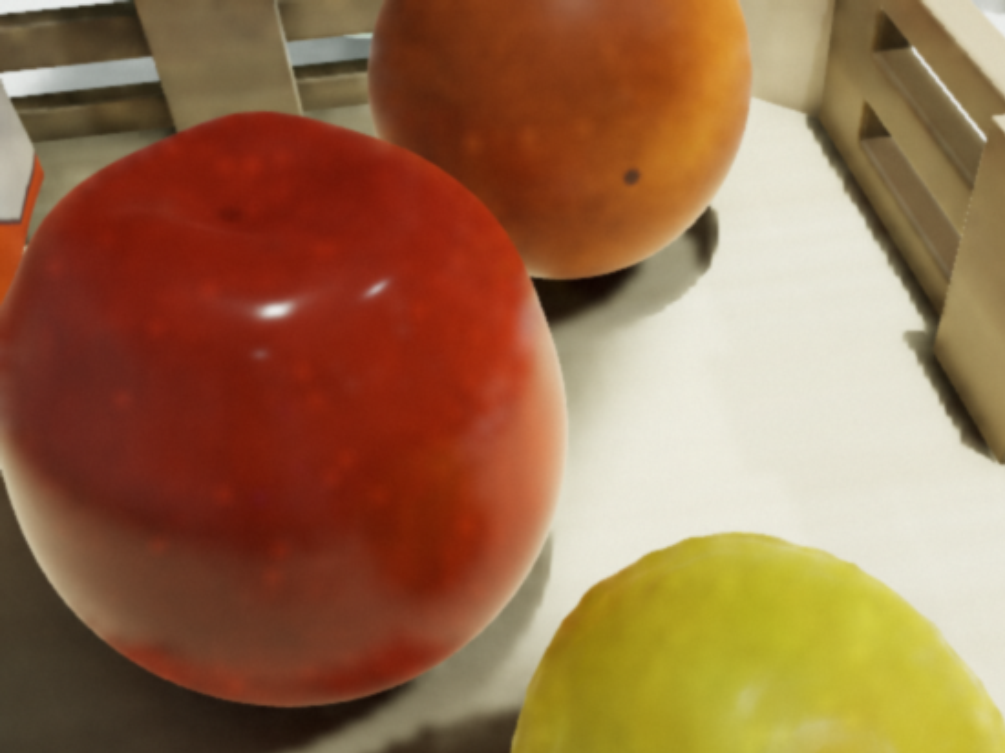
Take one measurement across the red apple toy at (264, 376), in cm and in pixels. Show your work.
Real size: about 7.4 cm
Endpoints: (169, 137), (389, 688)
Apparent size = sqrt((389 - 169)^2 + (688 - 137)^2) = 593 px
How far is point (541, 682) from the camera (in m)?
0.12
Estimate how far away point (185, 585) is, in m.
0.13
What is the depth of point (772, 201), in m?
0.25
